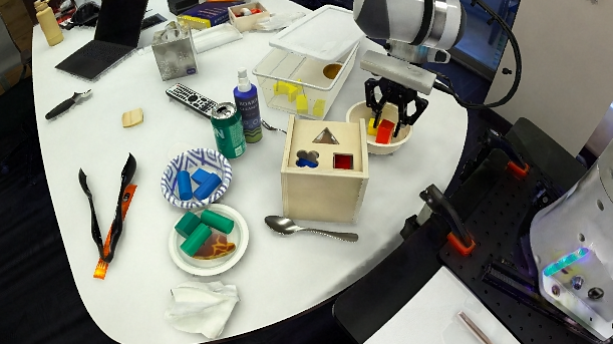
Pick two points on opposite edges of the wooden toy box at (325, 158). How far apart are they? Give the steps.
Actual size: about 18.5 cm
Endpoints: (322, 221), (328, 121)
Apparent size = sqrt((328 - 322)^2 + (221 - 121)^2) = 100 px
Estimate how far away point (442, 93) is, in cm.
81.9
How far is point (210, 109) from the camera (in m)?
0.815
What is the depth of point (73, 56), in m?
1.192
